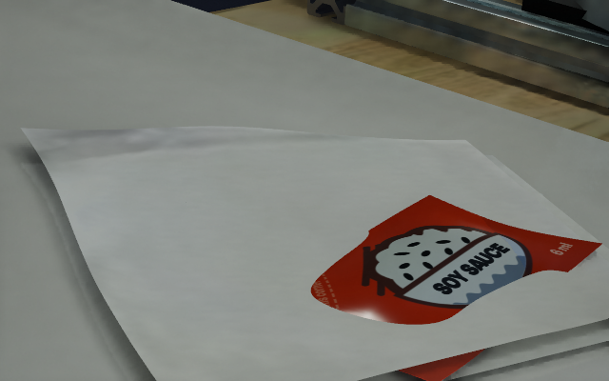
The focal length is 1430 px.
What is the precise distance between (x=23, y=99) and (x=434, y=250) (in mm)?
154

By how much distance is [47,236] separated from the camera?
0.332 metres

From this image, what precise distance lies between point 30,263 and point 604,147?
0.186 metres

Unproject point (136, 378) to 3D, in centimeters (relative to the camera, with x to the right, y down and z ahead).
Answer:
(-3.2, 3.6, 27.4)

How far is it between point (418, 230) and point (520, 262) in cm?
2.6

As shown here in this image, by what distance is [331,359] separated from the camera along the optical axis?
0.906 ft

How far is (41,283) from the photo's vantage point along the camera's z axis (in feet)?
1.014

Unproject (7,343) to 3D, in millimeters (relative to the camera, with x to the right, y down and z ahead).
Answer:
(-59, 30, 283)

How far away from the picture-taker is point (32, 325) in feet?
0.954

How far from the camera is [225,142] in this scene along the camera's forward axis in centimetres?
38.7

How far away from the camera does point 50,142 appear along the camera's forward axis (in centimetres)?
37.7

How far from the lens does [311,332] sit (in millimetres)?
287

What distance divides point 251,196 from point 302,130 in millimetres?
65

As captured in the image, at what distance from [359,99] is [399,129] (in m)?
0.028

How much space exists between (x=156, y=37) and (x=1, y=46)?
5.5 centimetres

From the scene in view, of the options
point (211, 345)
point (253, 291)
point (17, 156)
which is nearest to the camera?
point (211, 345)

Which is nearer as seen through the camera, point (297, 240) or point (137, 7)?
point (297, 240)

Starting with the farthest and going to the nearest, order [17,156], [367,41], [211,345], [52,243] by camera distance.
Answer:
1. [367,41]
2. [17,156]
3. [52,243]
4. [211,345]

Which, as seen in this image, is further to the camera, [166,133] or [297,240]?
[166,133]

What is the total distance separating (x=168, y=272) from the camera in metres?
0.311

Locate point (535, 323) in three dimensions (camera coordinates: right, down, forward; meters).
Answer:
(0.048, 0.028, 0.299)

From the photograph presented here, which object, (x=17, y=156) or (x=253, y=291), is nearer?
(x=253, y=291)

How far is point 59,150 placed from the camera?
0.372 meters
